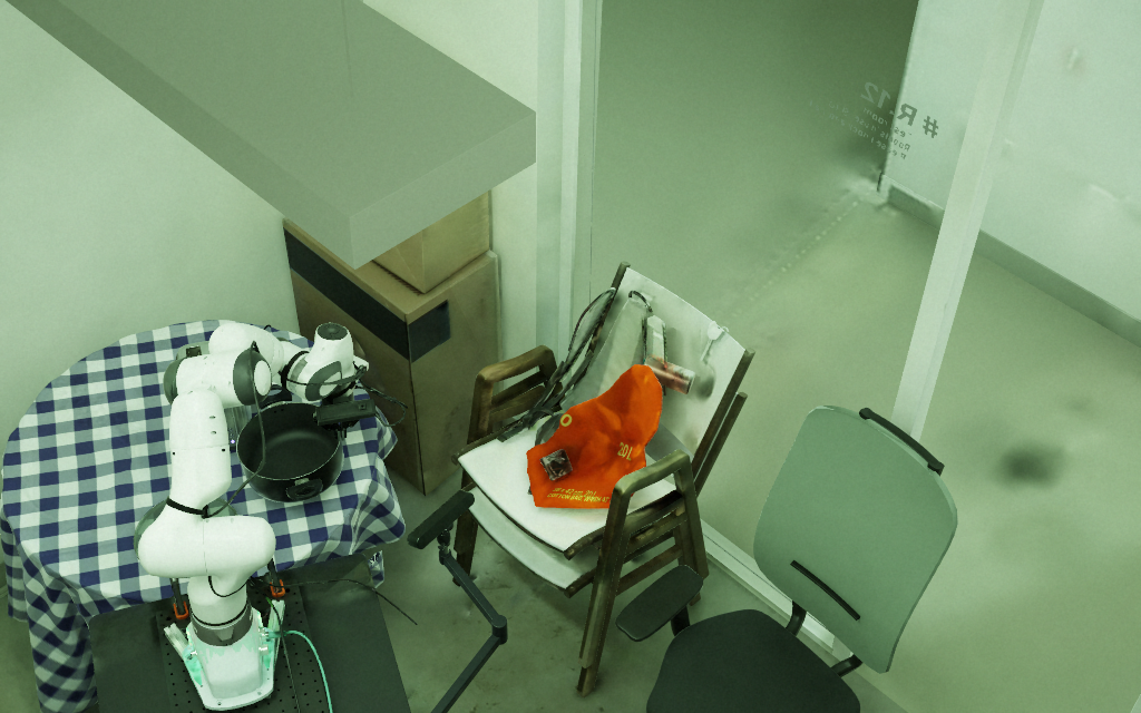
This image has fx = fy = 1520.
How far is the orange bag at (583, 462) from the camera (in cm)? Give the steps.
True size ≈ 43.0 cm
Edge pixels: (541, 507), (660, 384)
Size in pixels = √((660 − 541)² + (507 − 384)²) = 171 px
Distance = focal length × true size ÷ size in pixels = 1520 × 43.0 ÷ 171 = 382.2 cm
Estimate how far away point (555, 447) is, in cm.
394.6
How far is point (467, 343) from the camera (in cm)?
435.6
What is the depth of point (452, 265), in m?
4.150
